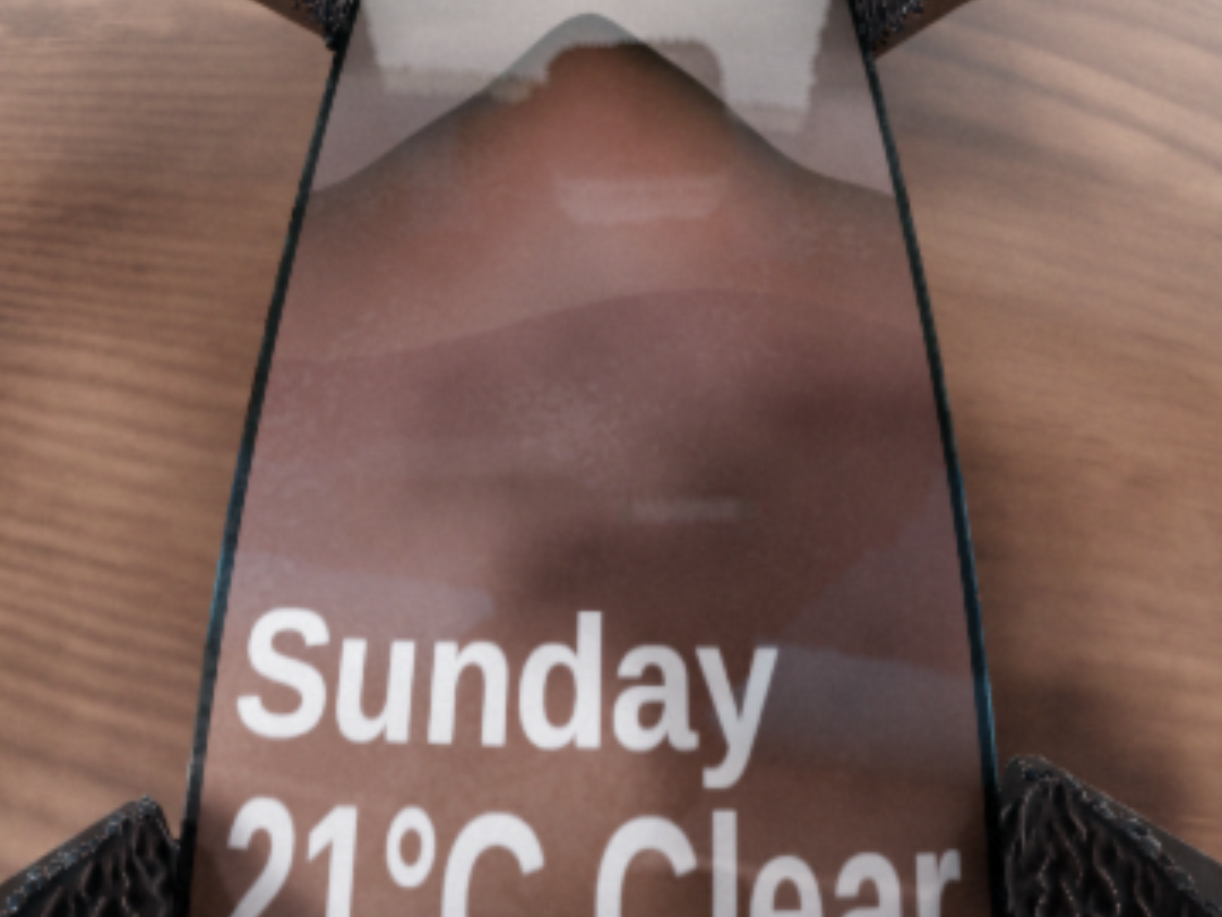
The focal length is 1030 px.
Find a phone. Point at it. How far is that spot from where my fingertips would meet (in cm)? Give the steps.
Where the fingertips would meet: pixel (588, 845), depth ≈ 9.2 cm
Phone: pixel (663, 490), depth ≈ 10.4 cm
Forward = object depth − fingertip depth = 10.4 − 9.2 = 1.2 cm
Right of the fingertips ≈ 0.8 cm
Down from the fingertips ≈ -3.3 cm
Distance = √(forward² + right² + down²) = √(1.2² + 0.8² + (-3.3)²) = 3.6 cm
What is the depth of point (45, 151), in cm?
17.4
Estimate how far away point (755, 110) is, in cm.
12.7
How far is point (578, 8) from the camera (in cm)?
13.7
